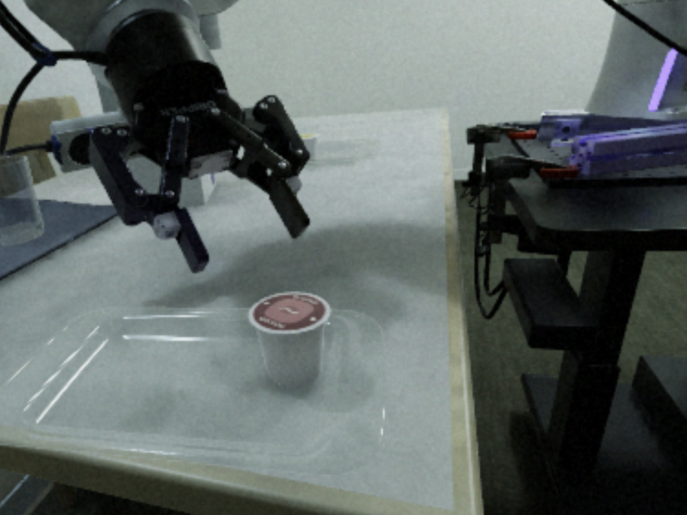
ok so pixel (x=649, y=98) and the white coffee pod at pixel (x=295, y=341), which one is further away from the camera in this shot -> pixel (x=649, y=98)
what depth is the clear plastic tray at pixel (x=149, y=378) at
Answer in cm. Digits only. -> 30.4
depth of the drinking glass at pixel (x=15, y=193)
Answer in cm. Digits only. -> 52.7
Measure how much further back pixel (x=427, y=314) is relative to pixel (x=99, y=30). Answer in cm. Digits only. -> 8.1
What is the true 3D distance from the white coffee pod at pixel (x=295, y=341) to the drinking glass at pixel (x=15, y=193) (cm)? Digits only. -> 46.4
